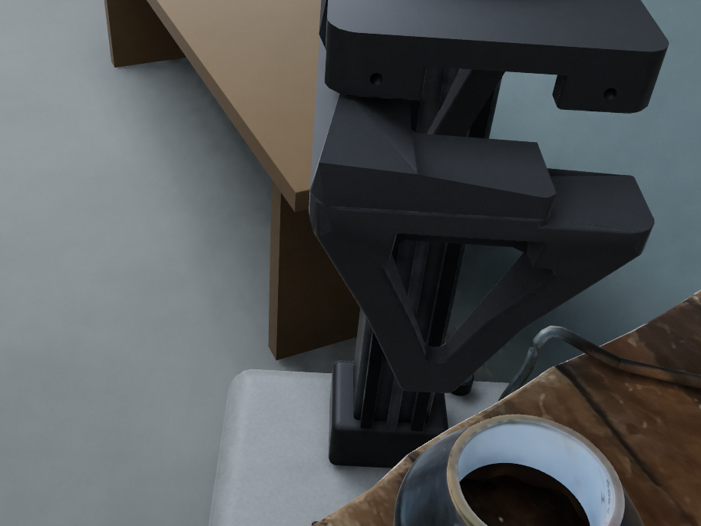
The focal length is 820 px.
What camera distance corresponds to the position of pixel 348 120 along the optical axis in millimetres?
156

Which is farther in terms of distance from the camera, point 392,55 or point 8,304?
point 8,304

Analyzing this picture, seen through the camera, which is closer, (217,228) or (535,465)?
(535,465)

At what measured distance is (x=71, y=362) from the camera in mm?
1511

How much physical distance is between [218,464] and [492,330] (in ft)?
3.38

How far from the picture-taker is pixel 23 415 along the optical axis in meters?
1.41

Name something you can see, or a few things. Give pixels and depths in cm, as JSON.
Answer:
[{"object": "dark cable", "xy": [522, 375], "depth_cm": 36.1}, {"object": "black tape roll", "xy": [510, 442], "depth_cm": 26.7}]

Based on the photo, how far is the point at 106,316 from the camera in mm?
1610

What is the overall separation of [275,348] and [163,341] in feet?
0.72

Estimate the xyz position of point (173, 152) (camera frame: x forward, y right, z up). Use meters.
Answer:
(2.077, -0.451, 0.281)

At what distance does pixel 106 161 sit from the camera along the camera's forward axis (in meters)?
2.02

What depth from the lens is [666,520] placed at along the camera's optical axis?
296 mm

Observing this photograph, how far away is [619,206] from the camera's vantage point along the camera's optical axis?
16.5cm

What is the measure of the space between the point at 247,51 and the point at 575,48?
4.694 feet

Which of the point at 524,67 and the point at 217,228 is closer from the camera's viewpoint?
the point at 524,67

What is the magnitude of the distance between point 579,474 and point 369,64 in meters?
0.16

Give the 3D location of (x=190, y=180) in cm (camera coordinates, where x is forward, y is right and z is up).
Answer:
(198.9, -39.1, 20.2)

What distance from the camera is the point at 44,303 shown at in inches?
63.93
